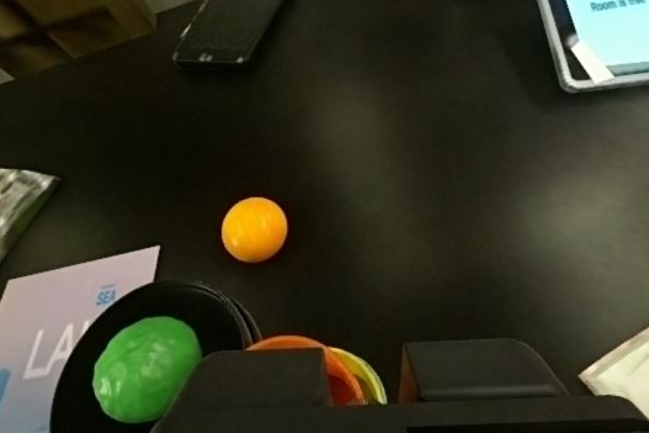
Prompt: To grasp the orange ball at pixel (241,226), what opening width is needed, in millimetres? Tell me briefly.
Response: 73 mm

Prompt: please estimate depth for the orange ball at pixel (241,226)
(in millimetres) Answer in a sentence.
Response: I'd estimate 352 mm.

